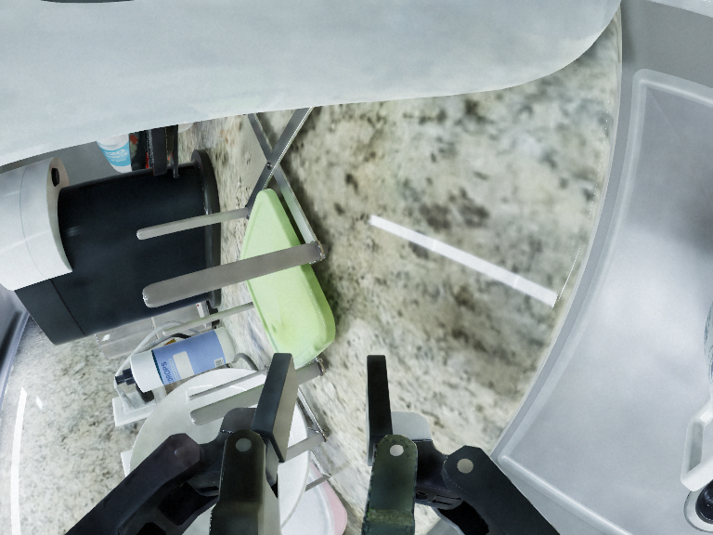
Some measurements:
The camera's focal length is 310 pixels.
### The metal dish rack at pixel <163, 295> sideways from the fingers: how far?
Close to 2.9 in left.

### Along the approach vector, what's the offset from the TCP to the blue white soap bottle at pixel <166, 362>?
I'd say 7.9 in.

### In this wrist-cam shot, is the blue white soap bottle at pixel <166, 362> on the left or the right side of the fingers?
I'm going with left.

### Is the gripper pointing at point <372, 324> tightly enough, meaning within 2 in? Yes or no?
yes

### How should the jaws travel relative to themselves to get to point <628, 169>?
Move the gripper 7.6 in right, 3.3 in up and 2.8 in forward.

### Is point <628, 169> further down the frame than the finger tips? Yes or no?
No.

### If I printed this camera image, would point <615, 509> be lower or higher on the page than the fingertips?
In the camera image, point <615, 509> appears lower than the fingertips.

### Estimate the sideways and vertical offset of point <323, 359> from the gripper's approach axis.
To line the gripper up with point <323, 359> in its own frame, it should move 0.5 in left and 2.5 in down.

